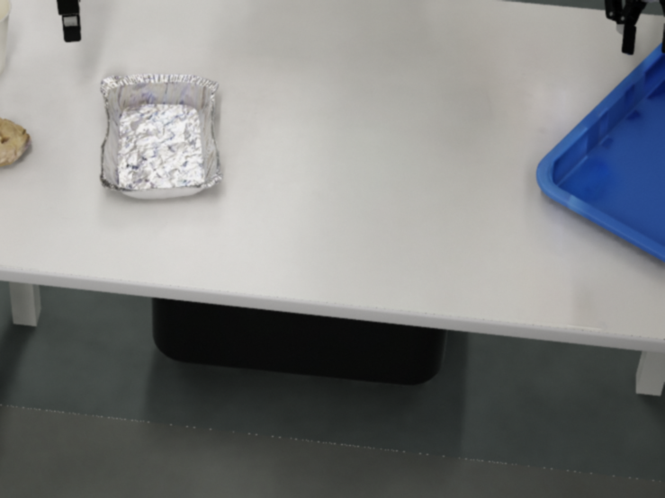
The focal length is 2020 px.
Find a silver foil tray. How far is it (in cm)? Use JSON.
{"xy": [168, 131], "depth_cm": 267.0}
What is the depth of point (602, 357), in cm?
338.4
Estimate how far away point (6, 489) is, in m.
3.201
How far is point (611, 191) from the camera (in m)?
2.601
